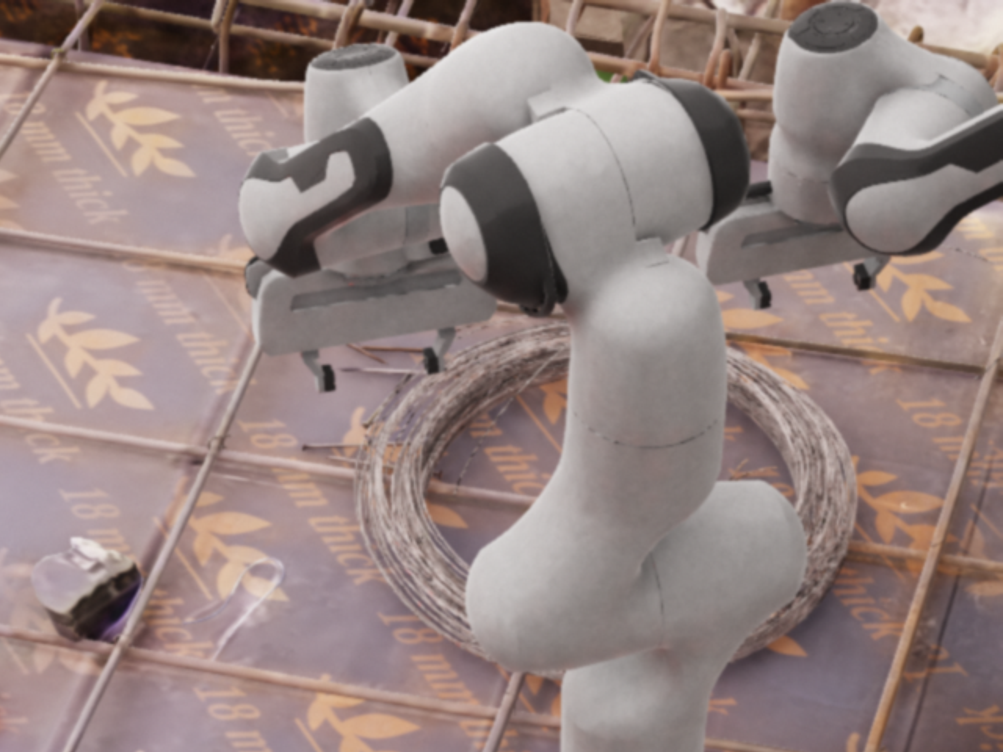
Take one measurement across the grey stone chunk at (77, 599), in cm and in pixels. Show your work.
True span ≈ 8.7 cm
Edge pixels: (60, 635), (103, 549)
Span in pixels = √((103 - 60)² + (635 - 549)²) = 96 px
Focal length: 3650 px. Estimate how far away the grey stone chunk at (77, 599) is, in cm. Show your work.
Distance from the camera = focal length × true span / span in pixels = 3650 × 8.7 / 96 = 330.8 cm
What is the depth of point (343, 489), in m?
3.25
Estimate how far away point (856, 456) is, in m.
3.26
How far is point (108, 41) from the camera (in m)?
3.96
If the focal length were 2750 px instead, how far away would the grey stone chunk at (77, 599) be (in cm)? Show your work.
Distance from the camera = focal length × true span / span in pixels = 2750 × 8.7 / 96 = 249.2 cm
